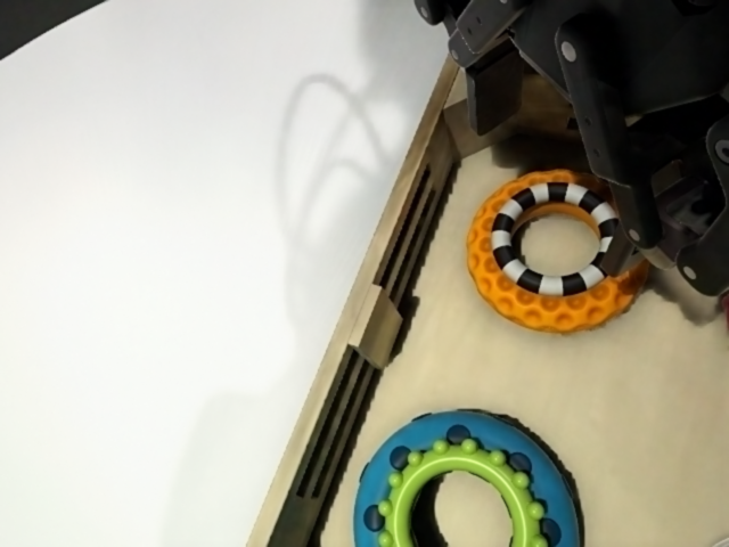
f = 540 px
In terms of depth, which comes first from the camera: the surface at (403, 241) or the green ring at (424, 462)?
the green ring at (424, 462)
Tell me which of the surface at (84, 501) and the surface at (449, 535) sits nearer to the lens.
the surface at (449, 535)
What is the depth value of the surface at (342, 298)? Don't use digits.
three hundred twelve millimetres
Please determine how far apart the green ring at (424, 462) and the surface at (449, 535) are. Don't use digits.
forty-eight millimetres
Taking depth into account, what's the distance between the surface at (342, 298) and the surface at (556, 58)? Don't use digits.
one hundred ninety-four millimetres
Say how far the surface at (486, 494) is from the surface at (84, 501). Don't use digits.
two hundred twenty-three millimetres
